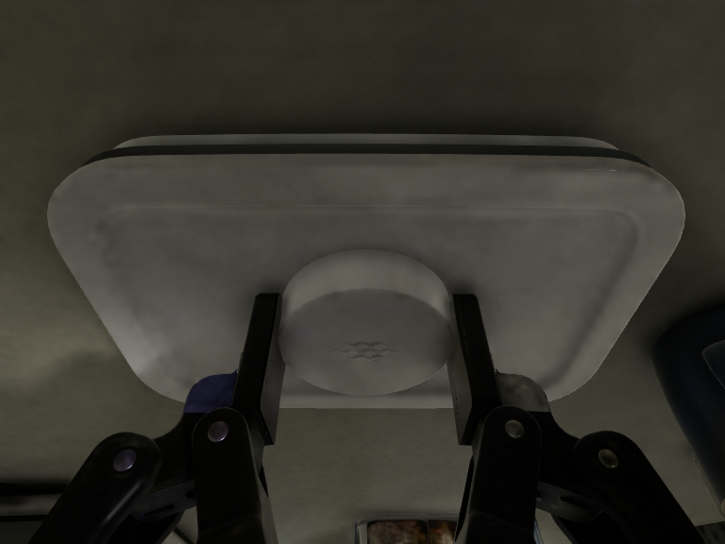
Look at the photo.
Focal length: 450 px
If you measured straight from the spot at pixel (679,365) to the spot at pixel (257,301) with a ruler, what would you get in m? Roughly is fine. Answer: About 0.17 metres
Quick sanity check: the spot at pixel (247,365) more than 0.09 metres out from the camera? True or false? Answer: True
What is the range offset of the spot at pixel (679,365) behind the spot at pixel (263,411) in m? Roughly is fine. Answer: About 0.08 metres
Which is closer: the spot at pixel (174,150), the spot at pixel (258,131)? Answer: The spot at pixel (174,150)
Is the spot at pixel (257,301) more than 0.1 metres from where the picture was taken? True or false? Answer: True
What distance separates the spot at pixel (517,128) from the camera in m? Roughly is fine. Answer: About 0.13 metres
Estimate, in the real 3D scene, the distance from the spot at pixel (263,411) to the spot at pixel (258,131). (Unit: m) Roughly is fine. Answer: About 0.08 metres
